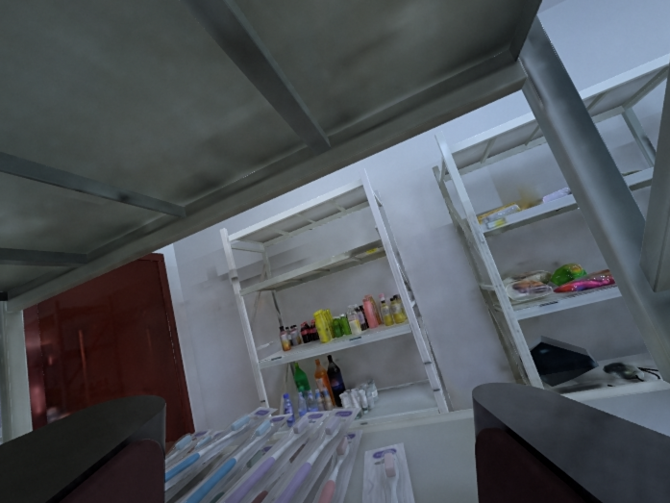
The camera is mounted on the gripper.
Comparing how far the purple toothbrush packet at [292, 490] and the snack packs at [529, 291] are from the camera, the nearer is the purple toothbrush packet.
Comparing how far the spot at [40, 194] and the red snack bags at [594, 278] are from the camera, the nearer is the spot at [40, 194].
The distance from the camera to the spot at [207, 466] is 40 cm.
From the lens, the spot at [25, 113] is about 25 cm away.
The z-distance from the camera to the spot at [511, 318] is 143 cm.
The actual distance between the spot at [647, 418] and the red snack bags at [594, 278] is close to 150 cm.
